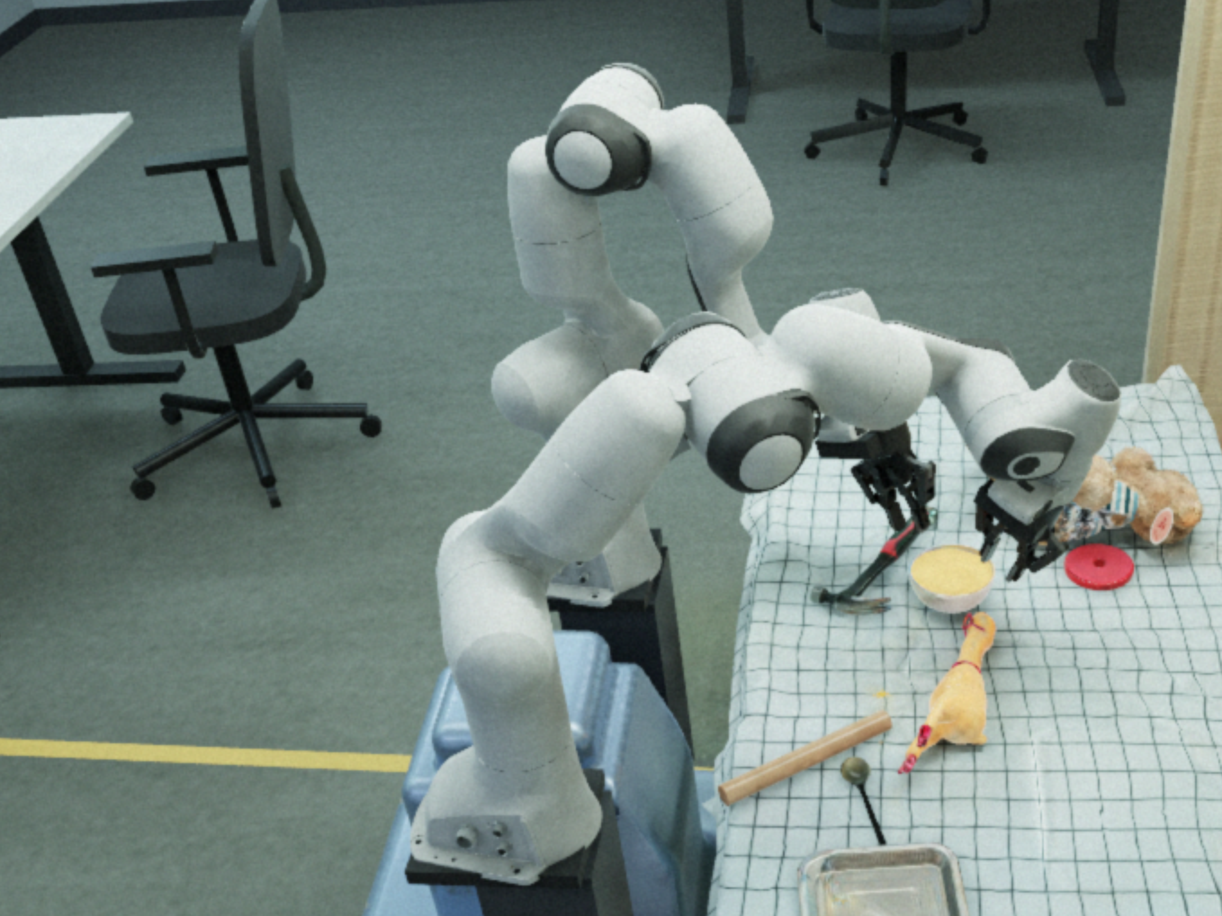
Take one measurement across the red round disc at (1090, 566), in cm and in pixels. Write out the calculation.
Real size ≈ 9.5 cm
Endpoints: (1064, 566), (1133, 566)
Apparent size = 1133 - 1064 = 69 px
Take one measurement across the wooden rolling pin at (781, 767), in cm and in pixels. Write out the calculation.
Real size ≈ 24.2 cm
Endpoints: (719, 797), (890, 717)
Apparent size = sqrt((890 - 719)^2 + (797 - 717)^2) = 189 px
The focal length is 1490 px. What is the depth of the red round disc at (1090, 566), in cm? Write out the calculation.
Distance from the camera = focal length * real size / apparent size = 1490 * 9.5 / 69 = 205.1 cm
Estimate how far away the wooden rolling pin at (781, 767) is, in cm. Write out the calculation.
Distance from the camera = focal length * real size / apparent size = 1490 * 24.2 / 189 = 190.8 cm
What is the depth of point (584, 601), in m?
2.083
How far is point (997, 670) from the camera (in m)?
1.939
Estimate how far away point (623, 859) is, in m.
1.891
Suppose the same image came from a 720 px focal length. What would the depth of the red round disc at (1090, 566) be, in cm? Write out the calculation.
Distance from the camera = focal length * real size / apparent size = 720 * 9.5 / 69 = 99.1 cm
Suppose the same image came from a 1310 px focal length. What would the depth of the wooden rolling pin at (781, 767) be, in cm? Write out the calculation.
Distance from the camera = focal length * real size / apparent size = 1310 * 24.2 / 189 = 167.7 cm
